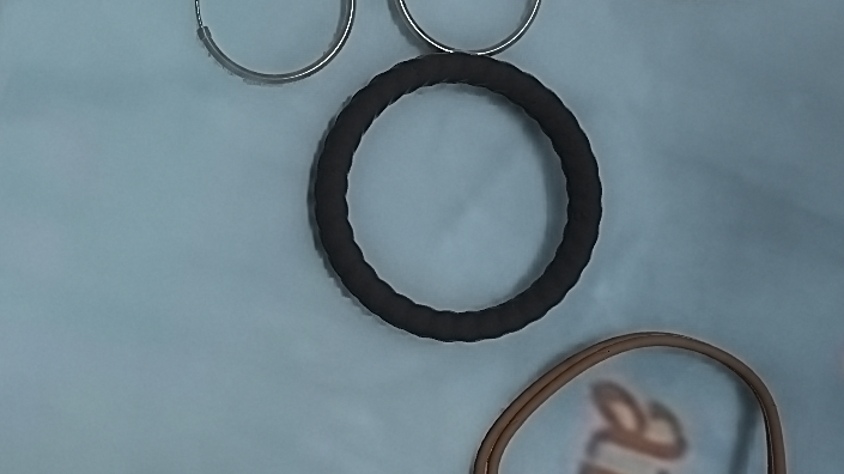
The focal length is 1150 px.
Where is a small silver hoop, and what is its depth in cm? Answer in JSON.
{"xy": [506, 43], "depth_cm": 22.1}
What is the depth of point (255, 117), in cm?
21.7
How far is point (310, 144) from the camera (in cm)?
21.9
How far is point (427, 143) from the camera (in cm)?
22.5
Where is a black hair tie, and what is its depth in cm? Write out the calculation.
Position in the image: (380, 301)
Endpoints: (355, 94), (562, 301)
Span in pixels = sqrt((562 - 355)**2 + (301 - 94)**2) = 293 px
True span ~ 5.5 cm
Depth = focal length * true span / span in pixels = 1150 * 5.5 / 293 = 21.6 cm
